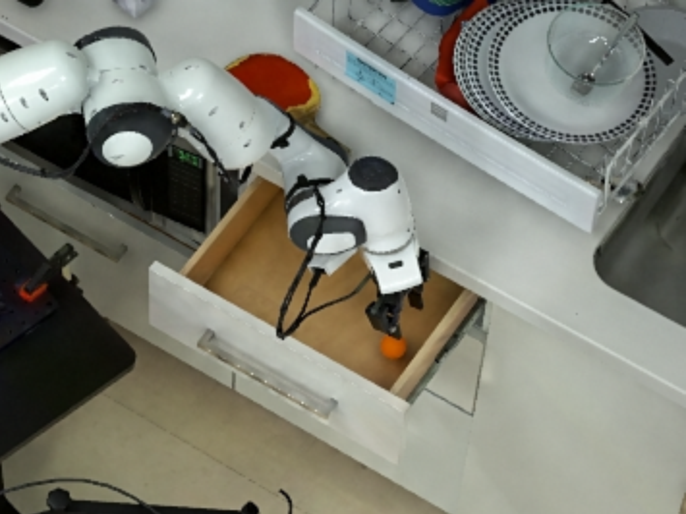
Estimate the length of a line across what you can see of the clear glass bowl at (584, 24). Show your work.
Real size ≈ 15.6 cm
Edge pixels: (545, 53), (645, 53)
Size in the image = 645 - 545 = 100 px
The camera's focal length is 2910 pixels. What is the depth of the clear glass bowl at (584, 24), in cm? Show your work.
Depth = focal length · real size / size in the image = 2910 · 15.6 / 100 = 454.0 cm
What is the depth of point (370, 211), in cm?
416.6
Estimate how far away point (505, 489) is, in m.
4.870
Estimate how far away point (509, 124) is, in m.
4.425
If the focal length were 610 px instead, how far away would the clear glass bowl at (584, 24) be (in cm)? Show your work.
Depth = focal length · real size / size in the image = 610 · 15.6 / 100 = 95.2 cm
